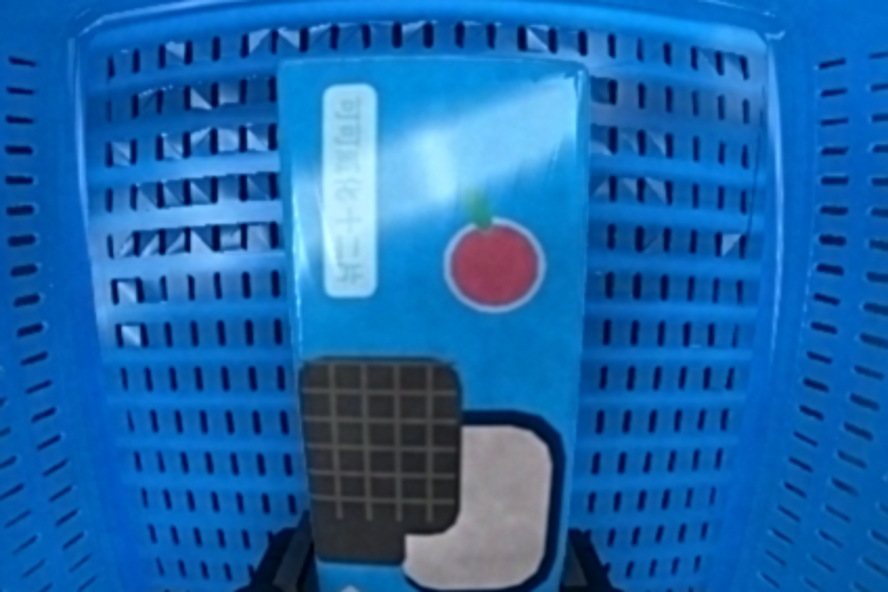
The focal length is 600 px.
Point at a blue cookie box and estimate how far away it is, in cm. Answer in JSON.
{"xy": [459, 166], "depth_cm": 9.2}
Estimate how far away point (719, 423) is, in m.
0.156
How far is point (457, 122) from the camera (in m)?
0.090
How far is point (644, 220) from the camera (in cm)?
14.0
